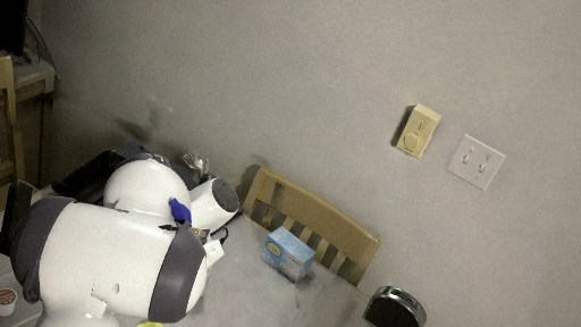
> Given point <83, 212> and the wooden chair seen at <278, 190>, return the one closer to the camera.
Point <83, 212>.
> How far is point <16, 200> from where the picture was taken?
1.16 m.
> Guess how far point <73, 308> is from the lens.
0.66 m.
